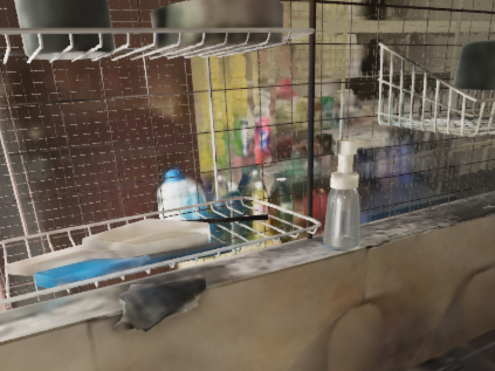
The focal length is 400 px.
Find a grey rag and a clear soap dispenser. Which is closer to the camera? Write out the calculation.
Grey rag: pixel (153, 299), depth: about 49.1 cm
Clear soap dispenser: pixel (345, 210), depth: about 62.8 cm
Comparison: 49.1 < 62.8
Answer: grey rag
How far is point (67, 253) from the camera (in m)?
0.437
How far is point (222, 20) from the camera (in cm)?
38.5
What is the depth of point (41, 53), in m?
0.391
